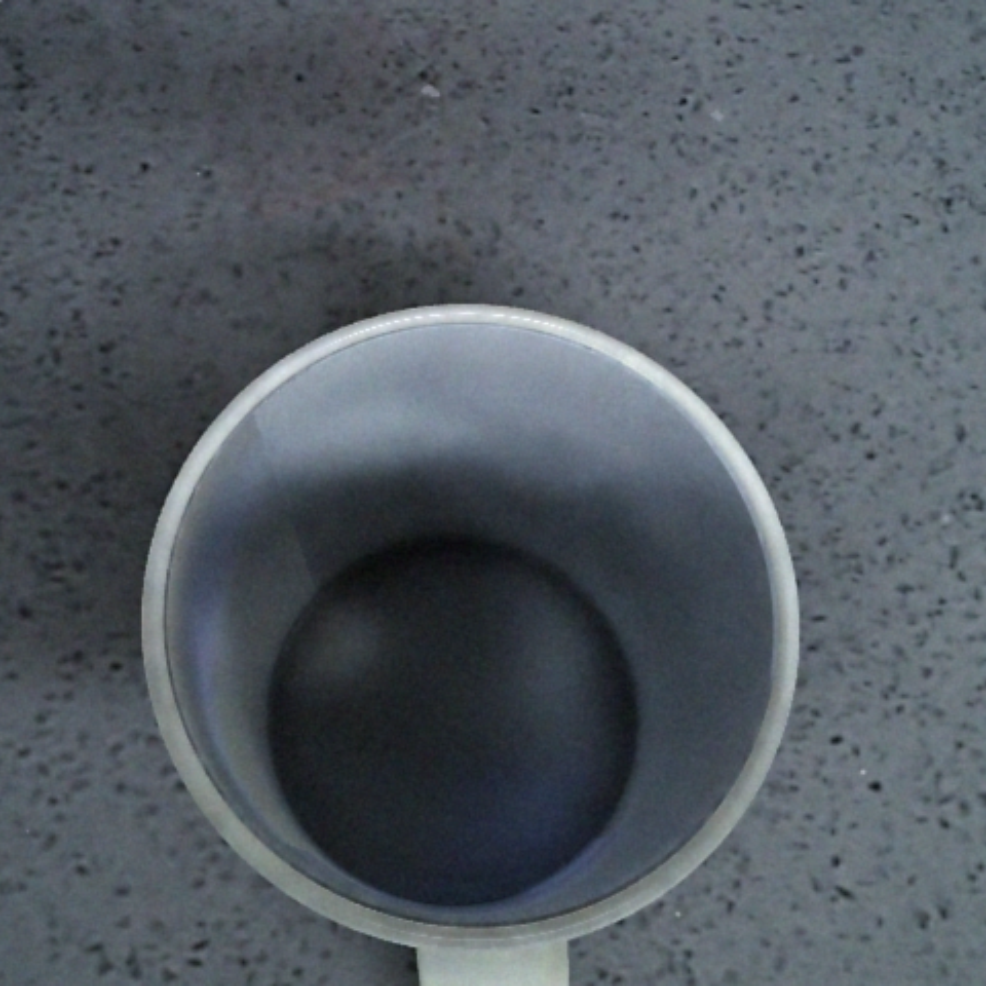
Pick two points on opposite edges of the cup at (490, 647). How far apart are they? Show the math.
Actual span ≈ 8.1 cm
Opposite edges: (238, 395), (703, 860)
Span in the image = √((703 − 238)² + (860 − 395)²) = 658 px
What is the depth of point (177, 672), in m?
0.159
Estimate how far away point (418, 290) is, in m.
0.280
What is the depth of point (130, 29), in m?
0.301
